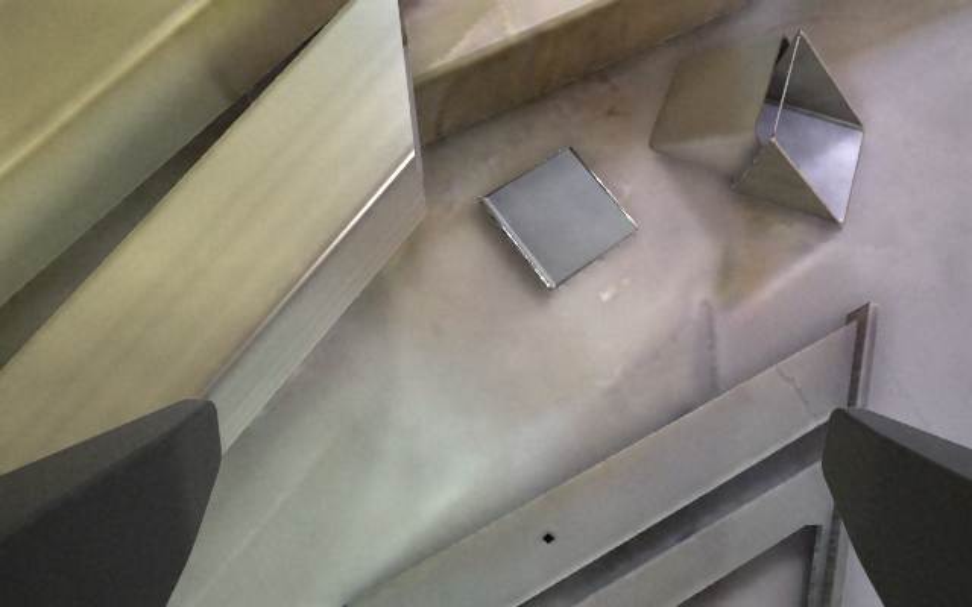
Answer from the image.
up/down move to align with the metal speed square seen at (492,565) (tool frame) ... down: 11.8 cm
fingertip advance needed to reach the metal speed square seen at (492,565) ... 12.1 cm
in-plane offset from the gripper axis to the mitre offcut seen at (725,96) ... right: 8.8 cm, up: 3.0 cm
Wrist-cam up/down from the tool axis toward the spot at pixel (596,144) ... up
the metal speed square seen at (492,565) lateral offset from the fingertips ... left: 0.2 cm
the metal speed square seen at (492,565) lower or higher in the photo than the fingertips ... lower
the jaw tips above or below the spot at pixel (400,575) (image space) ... above
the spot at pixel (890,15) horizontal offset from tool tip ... right: 17.1 cm
